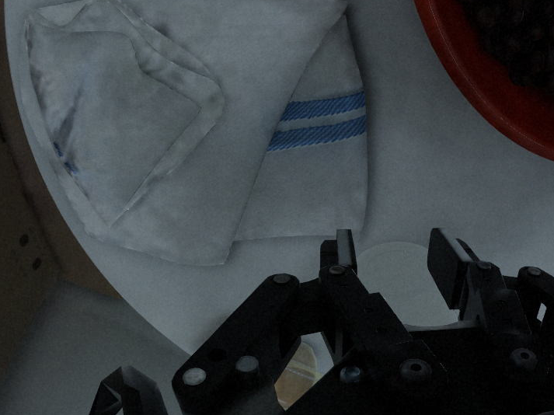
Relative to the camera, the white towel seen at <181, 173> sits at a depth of 22.0 centimeters.
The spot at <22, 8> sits 16.8 centimeters from the camera.
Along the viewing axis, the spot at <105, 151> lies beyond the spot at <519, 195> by 3.2 centimeters.
